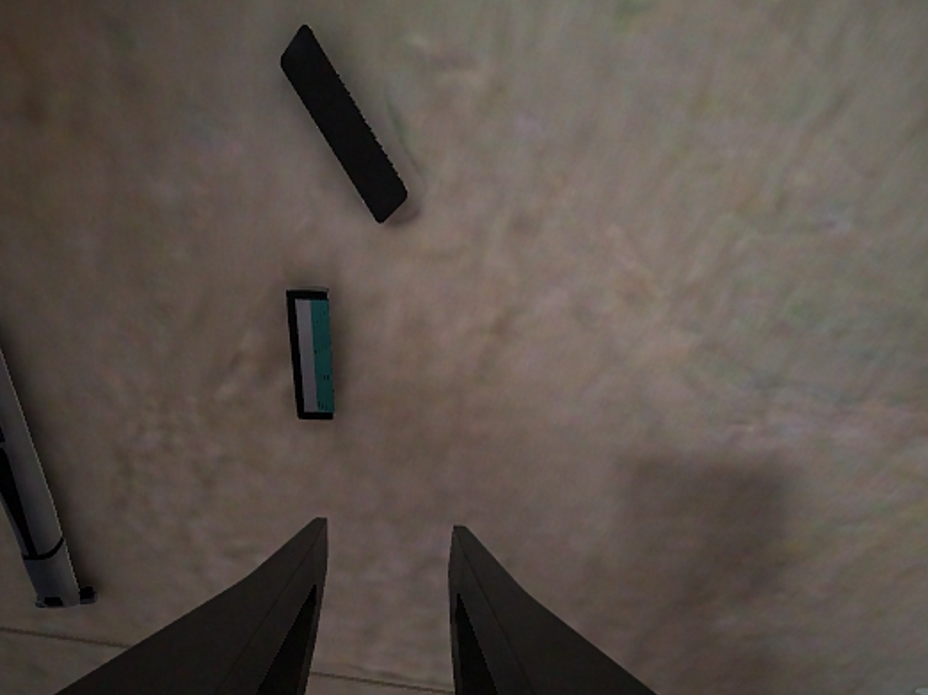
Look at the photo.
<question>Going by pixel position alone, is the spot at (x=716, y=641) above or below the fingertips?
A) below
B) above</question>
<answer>A</answer>
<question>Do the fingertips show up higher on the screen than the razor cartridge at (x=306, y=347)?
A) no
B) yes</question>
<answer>A</answer>
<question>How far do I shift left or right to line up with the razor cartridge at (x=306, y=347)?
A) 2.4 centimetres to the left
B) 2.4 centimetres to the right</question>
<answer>A</answer>
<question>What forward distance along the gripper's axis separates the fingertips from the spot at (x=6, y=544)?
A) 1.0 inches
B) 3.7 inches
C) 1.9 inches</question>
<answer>C</answer>
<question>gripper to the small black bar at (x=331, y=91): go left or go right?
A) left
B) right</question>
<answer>A</answer>
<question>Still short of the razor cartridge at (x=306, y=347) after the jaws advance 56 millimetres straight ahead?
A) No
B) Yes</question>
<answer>A</answer>
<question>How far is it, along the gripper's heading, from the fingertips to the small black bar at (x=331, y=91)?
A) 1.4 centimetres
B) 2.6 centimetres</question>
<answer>B</answer>
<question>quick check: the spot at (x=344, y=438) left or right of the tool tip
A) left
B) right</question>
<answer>A</answer>
